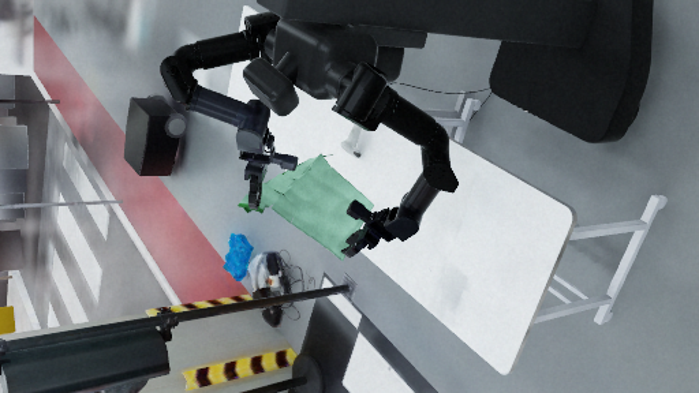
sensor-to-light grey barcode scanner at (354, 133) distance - 2.57 m.
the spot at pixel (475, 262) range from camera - 2.18 m.
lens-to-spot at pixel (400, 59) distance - 1.84 m.
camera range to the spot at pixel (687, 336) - 2.39 m.
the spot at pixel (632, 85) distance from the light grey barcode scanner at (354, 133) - 1.01 m.
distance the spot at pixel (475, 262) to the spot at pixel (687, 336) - 0.88 m.
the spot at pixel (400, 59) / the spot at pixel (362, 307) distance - 2.30 m.
